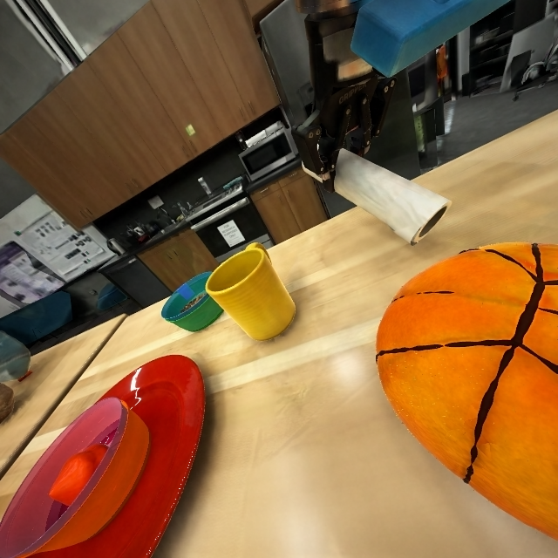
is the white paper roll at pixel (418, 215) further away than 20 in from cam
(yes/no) no
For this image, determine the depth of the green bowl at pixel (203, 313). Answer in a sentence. The camera is separated from the green bowl at pixel (203, 313) by 14.4 in.
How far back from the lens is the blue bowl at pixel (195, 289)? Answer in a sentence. Seen from the camera, the blue bowl at pixel (195, 289) lies at a depth of 17.9 in.
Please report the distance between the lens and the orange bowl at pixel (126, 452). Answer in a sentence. From where the picture was taken, the orange bowl at pixel (126, 452) is about 8.3 in away.
